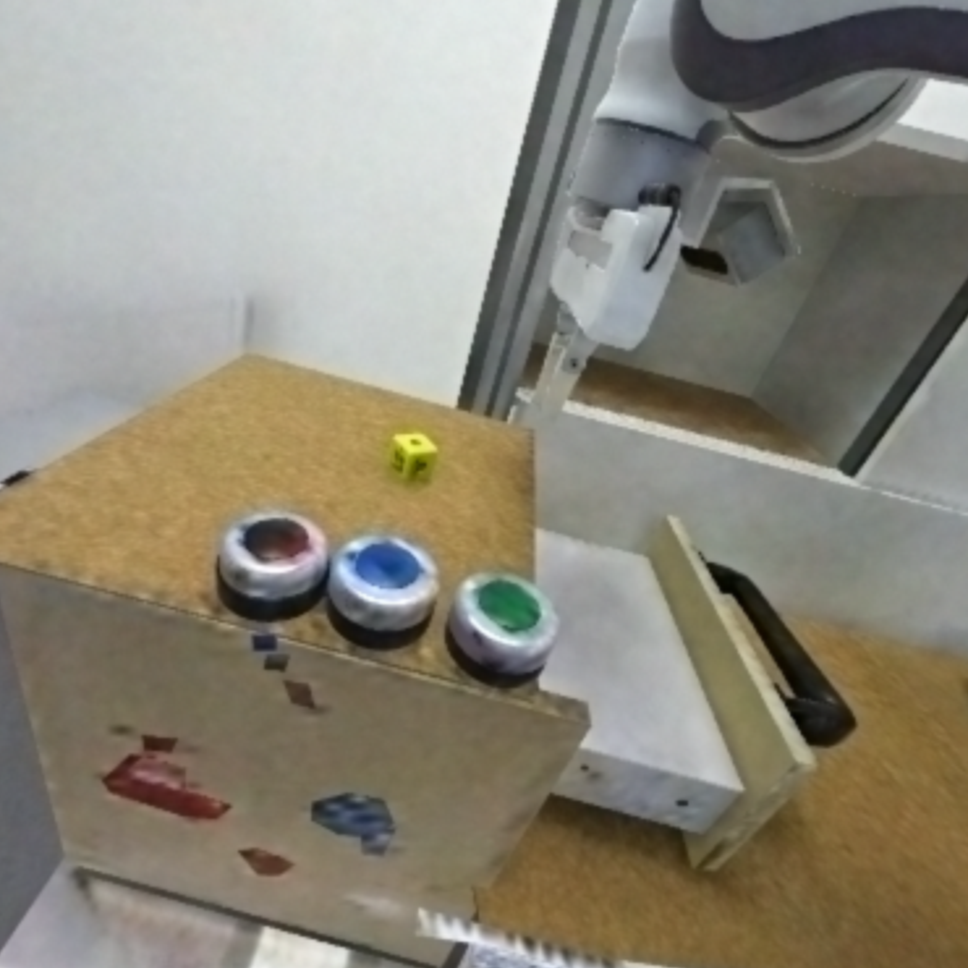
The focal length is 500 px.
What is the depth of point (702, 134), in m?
0.322
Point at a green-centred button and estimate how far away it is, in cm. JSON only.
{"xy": [501, 655], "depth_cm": 28.9}
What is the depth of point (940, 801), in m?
0.558
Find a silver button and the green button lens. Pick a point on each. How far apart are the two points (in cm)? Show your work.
Silver button: at (375, 616), depth ≈ 29.2 cm
Green button lens: at (514, 600), depth ≈ 31.5 cm
Gap in the image plane ≈ 8.6 cm
Depth gap = 31.5 - 29.2 = 2.3 cm
Straight-line distance = √(gap in the image plane² + depth gap²) = √(8.6² + 2.3²) = 8.9 cm
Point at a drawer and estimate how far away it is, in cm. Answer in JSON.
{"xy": [697, 678], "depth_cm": 49.5}
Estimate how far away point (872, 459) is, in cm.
67.5
